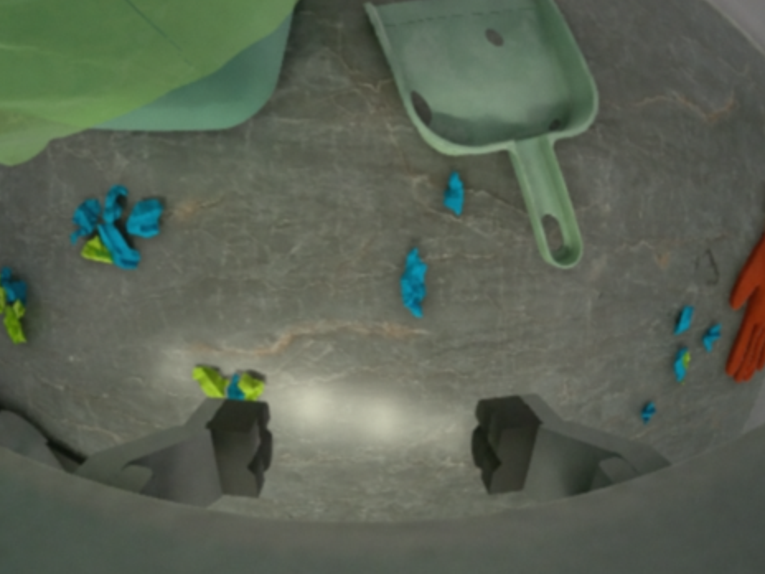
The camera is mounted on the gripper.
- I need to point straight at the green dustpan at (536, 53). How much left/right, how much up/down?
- right 128 mm / up 172 mm
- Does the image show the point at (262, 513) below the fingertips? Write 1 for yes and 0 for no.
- 1
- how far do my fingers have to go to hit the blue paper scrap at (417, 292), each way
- right 35 mm / up 1 mm / forward 158 mm
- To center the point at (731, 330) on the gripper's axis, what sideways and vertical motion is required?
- right 399 mm / down 55 mm
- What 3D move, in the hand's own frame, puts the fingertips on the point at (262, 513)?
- left 83 mm / down 202 mm / forward 166 mm
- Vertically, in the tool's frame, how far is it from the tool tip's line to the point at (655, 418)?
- down 135 mm
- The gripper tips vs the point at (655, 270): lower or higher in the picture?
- lower
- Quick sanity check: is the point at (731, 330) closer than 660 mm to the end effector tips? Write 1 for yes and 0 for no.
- 1
